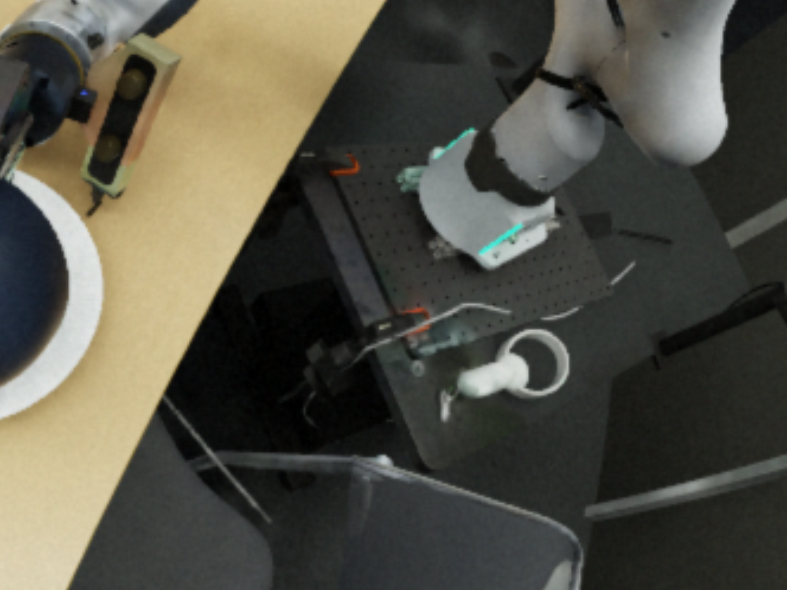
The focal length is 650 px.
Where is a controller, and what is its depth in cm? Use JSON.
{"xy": [482, 382], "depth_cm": 77.6}
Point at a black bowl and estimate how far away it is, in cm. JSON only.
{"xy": [1, 302], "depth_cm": 35.2}
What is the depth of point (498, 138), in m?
0.712
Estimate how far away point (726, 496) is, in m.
1.614
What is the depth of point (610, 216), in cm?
110.8
